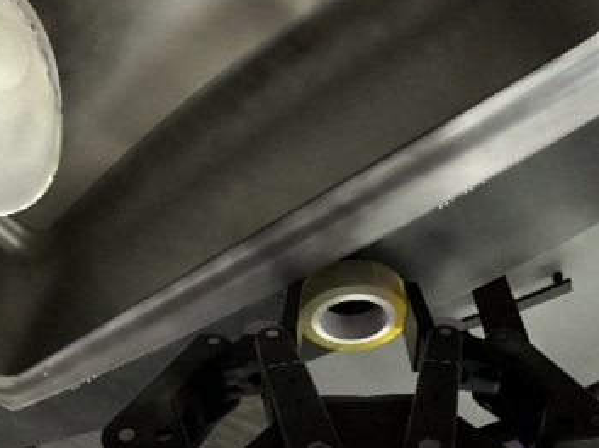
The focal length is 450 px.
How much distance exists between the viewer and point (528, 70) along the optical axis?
0.123m

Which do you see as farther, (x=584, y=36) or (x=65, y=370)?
(x=65, y=370)

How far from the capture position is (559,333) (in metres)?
1.726

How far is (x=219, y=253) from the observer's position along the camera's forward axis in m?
0.179

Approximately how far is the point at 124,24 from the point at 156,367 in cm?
20.5

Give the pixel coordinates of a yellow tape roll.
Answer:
[340,289]

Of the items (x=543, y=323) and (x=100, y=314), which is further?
(x=543, y=323)

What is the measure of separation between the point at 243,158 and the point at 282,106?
3.9 centimetres

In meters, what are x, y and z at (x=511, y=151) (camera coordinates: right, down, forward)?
(0.071, -0.024, 0.139)

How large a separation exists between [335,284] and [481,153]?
0.072 meters

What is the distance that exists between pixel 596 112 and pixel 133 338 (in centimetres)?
22.9

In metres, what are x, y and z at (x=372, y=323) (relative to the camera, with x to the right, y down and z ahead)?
(0.032, 0.044, 0.194)

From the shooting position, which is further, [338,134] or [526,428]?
[338,134]

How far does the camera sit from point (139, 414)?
4.25 inches

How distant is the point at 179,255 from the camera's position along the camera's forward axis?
8.09 inches

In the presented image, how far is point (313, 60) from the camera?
242 millimetres

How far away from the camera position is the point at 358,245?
16.9 cm

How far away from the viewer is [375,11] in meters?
0.223
